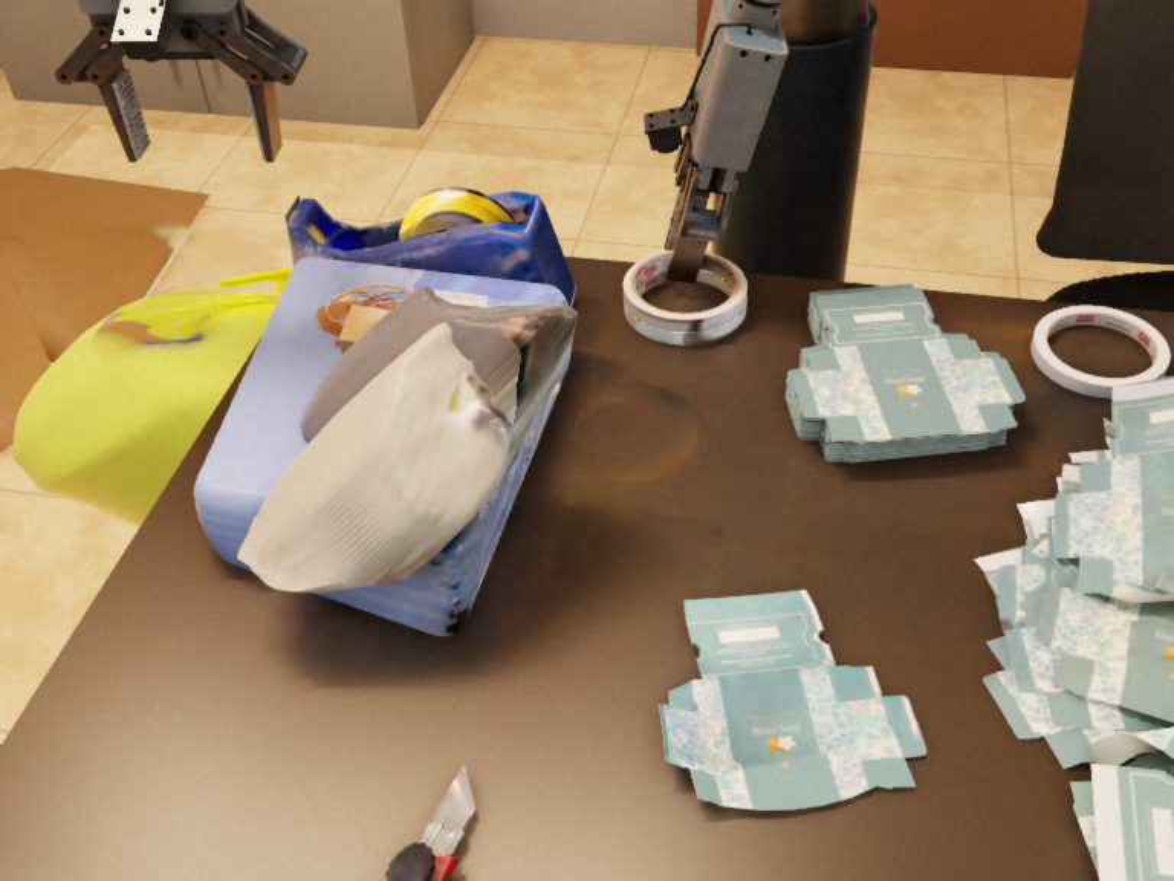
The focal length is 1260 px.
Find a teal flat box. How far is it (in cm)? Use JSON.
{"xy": [888, 341], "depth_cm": 90.3}
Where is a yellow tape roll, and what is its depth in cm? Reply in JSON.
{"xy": [467, 204], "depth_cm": 92.4}
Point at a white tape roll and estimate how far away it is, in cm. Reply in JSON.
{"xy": [1104, 390], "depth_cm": 89.0}
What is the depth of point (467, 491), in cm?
70.2
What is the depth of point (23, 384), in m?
2.046
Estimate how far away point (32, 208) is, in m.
2.553
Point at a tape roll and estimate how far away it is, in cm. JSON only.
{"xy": [684, 340], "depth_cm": 95.3}
